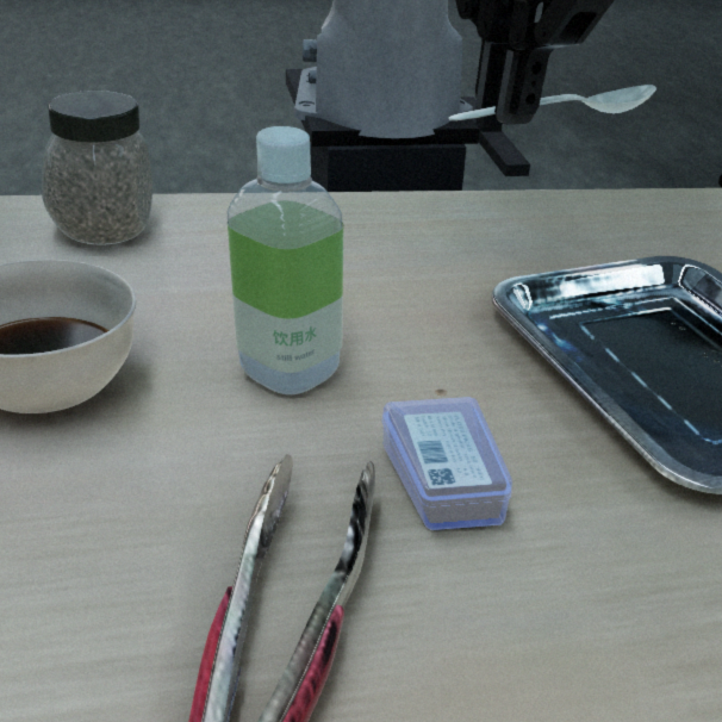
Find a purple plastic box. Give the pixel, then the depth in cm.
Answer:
(418, 435), 56.8 cm

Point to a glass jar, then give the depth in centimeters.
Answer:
(105,203), 78.5 centimeters

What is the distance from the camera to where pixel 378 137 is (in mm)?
1032

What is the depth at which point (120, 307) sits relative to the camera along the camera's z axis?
65.8 cm

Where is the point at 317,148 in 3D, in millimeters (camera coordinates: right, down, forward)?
(-45, -221, 1097)

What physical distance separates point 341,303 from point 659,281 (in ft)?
0.94

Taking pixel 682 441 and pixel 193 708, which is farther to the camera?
pixel 682 441

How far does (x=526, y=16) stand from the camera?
51.8 cm

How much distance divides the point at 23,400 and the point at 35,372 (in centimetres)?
2.4

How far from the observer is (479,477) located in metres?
0.54

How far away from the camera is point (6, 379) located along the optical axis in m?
0.58

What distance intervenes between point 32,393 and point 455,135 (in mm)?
596

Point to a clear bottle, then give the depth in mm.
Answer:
(285, 241), 595 mm

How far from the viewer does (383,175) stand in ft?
3.46

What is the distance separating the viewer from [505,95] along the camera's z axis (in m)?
0.54

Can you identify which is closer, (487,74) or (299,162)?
(487,74)

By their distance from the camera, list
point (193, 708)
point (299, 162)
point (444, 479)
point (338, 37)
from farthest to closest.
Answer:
point (338, 37)
point (299, 162)
point (444, 479)
point (193, 708)

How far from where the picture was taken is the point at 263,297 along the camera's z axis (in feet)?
2.03

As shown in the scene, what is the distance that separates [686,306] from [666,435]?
0.18 meters

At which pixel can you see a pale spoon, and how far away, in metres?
(605, 100), 0.612 metres

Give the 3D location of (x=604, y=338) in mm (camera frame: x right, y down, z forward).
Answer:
(171, -15, 728)
